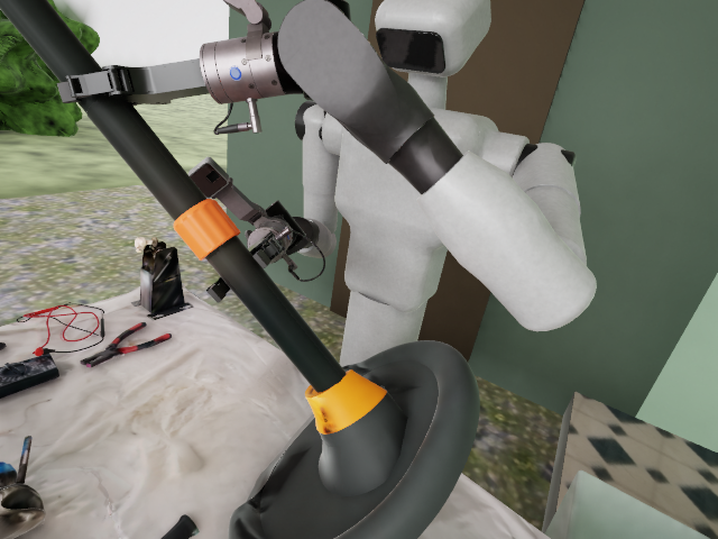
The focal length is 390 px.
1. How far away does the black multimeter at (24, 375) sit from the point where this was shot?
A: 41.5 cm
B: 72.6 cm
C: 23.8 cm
B: 72.6 cm
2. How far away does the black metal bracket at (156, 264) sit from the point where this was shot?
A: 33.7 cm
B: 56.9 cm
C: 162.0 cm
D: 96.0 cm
D: 96.0 cm
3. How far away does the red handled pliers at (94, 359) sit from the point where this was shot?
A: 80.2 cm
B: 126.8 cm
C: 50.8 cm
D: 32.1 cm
A: 80.2 cm
